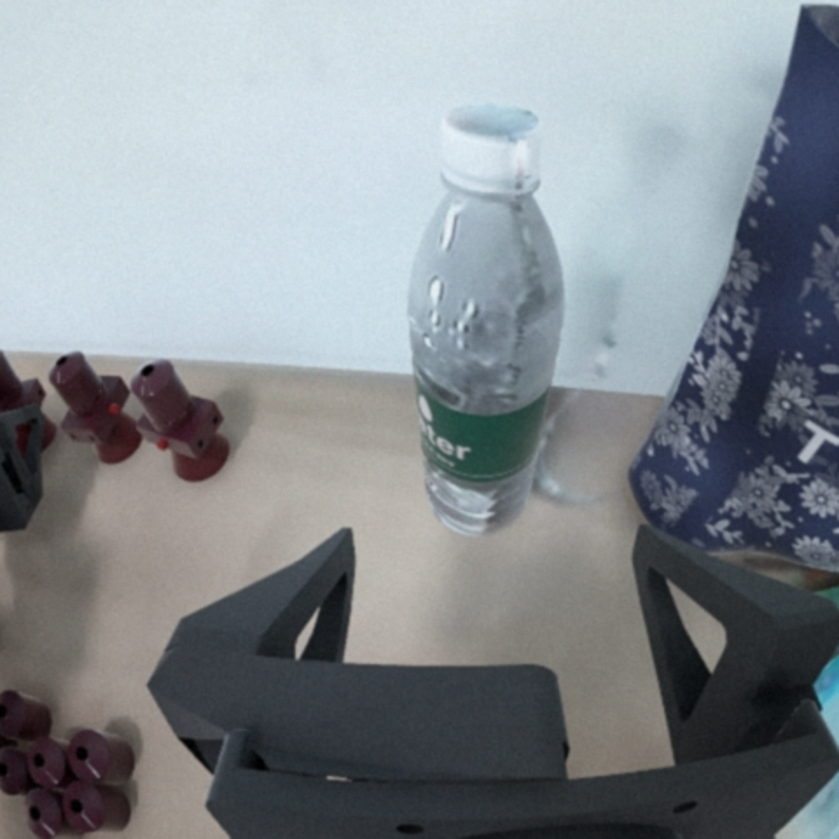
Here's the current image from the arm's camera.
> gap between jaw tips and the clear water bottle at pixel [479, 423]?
6.5 cm.
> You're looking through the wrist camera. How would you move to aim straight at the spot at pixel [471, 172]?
Left 0.8 cm / up 10.7 cm.
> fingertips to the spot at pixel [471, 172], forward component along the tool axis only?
3.3 cm.
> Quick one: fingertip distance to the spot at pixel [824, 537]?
16.9 cm.
